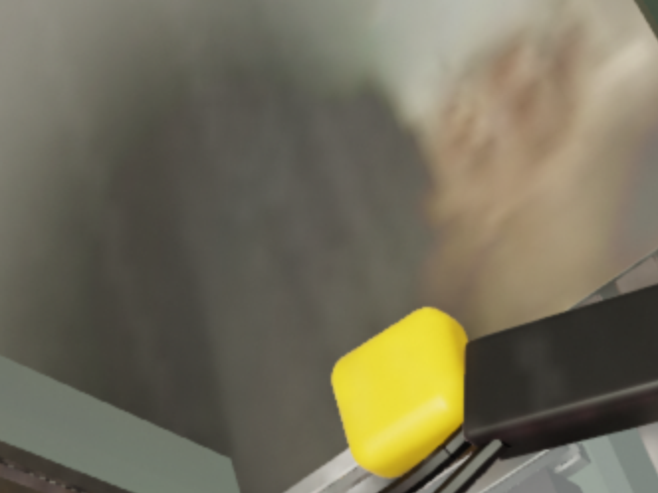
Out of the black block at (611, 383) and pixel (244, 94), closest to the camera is the black block at (611, 383).
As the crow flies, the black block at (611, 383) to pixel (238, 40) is 379 mm.
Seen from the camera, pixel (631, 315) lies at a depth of 610 mm.
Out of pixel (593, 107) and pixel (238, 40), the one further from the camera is pixel (238, 40).
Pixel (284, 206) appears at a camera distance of 819 mm.
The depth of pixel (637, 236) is 674 mm.
